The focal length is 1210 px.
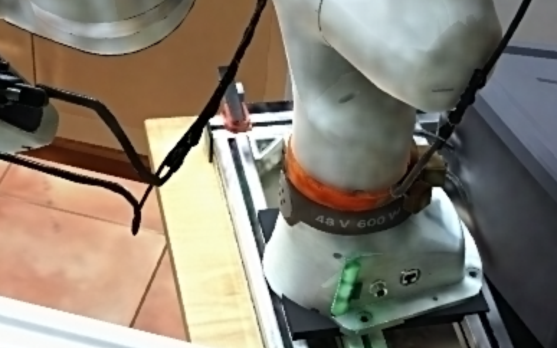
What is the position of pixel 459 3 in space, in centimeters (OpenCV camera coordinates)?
(13.7, -12.9, 91.2)

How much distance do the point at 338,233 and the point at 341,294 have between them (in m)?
0.07

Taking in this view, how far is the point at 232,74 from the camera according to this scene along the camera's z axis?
0.58 metres

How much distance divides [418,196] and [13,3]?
57.3cm

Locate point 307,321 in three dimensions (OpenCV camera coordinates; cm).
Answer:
(2.8, 14.3, 116.8)

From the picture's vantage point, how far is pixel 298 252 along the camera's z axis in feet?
3.79

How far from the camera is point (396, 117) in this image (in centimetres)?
105.6

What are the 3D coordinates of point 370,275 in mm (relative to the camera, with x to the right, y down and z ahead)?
(88, 97, 1151)

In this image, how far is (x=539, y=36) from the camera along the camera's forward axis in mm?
2013

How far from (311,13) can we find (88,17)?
0.44m

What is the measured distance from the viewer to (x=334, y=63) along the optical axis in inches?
41.15

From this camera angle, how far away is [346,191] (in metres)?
1.08

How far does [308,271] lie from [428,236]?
0.12 meters

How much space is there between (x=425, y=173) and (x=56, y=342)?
1.246ft

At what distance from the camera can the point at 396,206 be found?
3.662ft

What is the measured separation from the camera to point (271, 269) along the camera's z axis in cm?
120.4

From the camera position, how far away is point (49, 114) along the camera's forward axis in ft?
2.00
